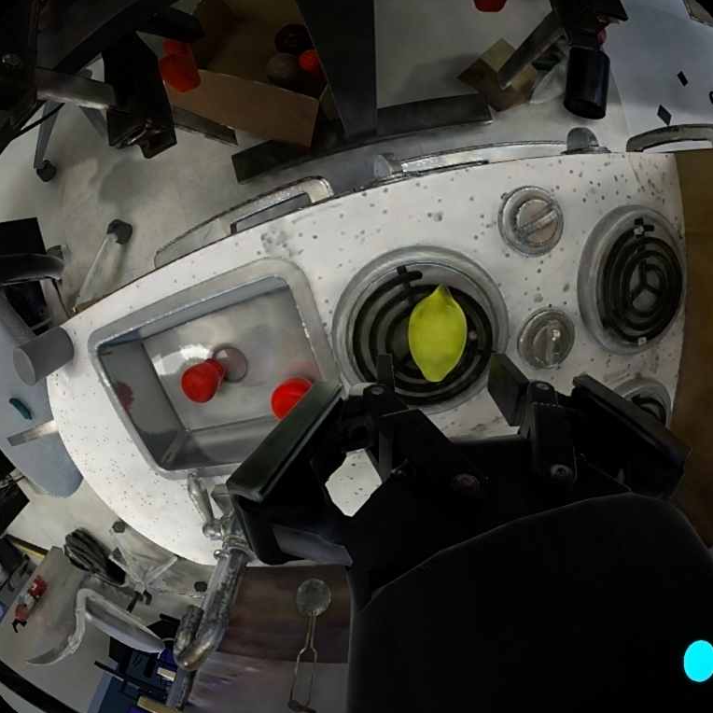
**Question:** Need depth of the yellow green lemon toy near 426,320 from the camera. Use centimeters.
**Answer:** 20.0

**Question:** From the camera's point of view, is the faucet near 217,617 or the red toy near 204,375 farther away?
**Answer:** red toy

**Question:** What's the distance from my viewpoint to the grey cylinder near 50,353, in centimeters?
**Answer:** 24.1

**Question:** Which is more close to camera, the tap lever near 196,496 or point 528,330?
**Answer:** point 528,330

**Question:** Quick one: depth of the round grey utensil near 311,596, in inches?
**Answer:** 10.9

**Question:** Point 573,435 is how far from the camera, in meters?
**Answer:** 0.115

